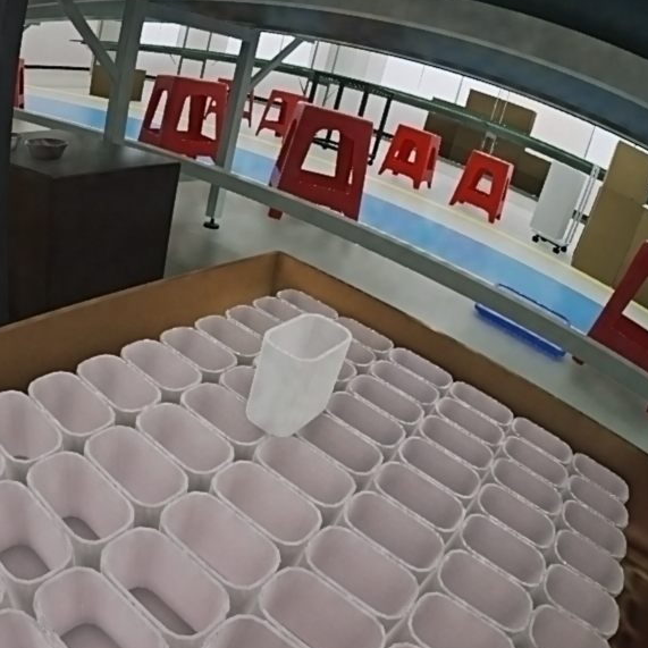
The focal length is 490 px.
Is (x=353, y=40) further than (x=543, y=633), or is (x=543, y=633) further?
(x=353, y=40)

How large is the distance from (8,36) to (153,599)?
2.156 feet

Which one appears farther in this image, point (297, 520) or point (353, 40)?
point (353, 40)

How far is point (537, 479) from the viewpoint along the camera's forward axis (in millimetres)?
250

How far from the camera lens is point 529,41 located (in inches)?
23.45

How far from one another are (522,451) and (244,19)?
138.2 centimetres

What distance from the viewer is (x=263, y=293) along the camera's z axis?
0.383 m

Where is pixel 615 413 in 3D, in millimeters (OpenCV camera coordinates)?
(860, 242, 1255)

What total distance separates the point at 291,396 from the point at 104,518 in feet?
0.310

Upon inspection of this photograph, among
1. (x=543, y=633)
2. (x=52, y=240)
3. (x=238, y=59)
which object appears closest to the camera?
(x=543, y=633)

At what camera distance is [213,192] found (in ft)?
5.001

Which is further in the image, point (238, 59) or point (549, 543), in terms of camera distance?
point (238, 59)

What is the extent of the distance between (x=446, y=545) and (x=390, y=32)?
0.989 metres

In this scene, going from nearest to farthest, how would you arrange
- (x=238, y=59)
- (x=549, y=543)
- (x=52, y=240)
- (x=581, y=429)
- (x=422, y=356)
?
1. (x=549, y=543)
2. (x=581, y=429)
3. (x=422, y=356)
4. (x=52, y=240)
5. (x=238, y=59)

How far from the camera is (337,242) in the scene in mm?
1818

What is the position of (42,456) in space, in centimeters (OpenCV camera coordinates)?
(-10.9, 5.1, 16.4)

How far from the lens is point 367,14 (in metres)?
0.705

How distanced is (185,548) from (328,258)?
1.502 m

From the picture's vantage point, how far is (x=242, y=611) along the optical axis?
154 mm

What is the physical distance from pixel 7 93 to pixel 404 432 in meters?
0.637

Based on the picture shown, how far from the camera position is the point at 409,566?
17.4 cm

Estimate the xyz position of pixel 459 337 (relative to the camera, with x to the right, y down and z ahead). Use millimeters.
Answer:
(382, 35, 1357)

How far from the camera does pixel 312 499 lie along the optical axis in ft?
0.630
